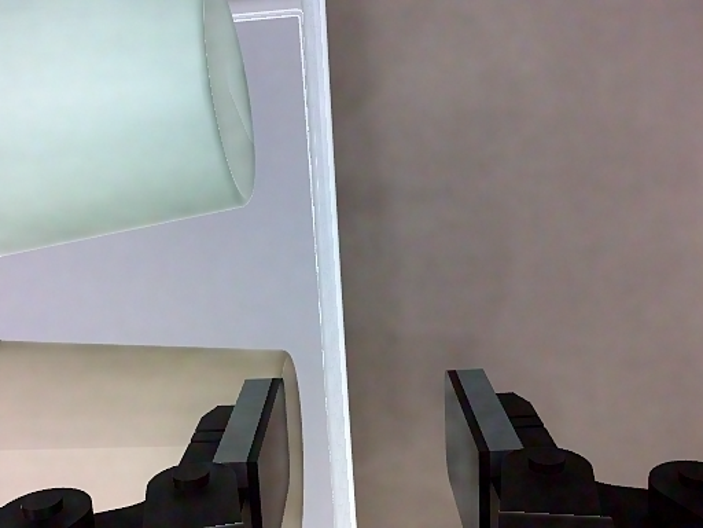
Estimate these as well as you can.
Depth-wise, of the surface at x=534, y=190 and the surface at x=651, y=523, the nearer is the surface at x=651, y=523.
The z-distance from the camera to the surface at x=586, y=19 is 25.1 cm.
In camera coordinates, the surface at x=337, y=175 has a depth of 26.4 cm.
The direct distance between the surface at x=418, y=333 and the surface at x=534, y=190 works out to 5.8 cm.
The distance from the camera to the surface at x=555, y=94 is 25.4 cm.
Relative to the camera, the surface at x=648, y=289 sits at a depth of 25.6 cm.
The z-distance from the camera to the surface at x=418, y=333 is 26.6 cm.
